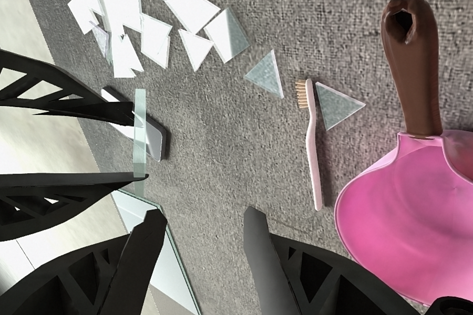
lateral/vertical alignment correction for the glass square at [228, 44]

3.9 cm to the right and 3.3 cm up.

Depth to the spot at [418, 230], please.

Roughly 45.4 cm.

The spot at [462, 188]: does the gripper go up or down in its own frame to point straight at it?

You'd move down.

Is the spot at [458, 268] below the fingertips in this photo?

Yes.

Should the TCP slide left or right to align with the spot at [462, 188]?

I'd say right.

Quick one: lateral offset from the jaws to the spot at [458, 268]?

Maybe 26.2 cm to the right.

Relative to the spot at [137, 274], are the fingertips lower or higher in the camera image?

The fingertips are higher in the camera image.

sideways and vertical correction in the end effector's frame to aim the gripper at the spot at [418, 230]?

Go 24.5 cm to the right and 15.5 cm down.

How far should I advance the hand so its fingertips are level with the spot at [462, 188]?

Estimated 25.7 cm.

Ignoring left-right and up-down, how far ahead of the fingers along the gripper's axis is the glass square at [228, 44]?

40.8 cm along the approach axis.

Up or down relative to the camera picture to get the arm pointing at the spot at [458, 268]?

Shift down.

